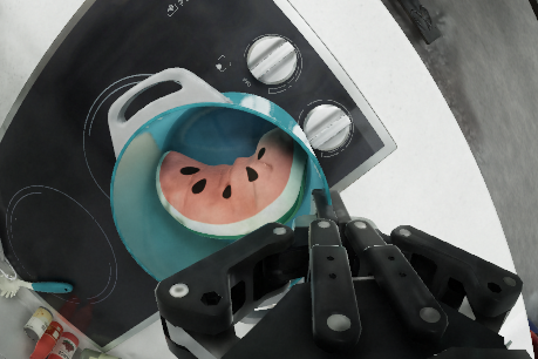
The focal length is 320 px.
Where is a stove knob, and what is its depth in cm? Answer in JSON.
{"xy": [318, 131], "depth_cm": 26.1}
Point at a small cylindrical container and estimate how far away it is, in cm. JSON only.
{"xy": [36, 332], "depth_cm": 32.9}
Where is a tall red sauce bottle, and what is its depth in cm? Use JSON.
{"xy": [66, 350], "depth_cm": 35.7}
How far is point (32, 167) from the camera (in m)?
0.28
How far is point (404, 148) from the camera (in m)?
0.29
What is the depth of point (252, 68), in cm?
24.2
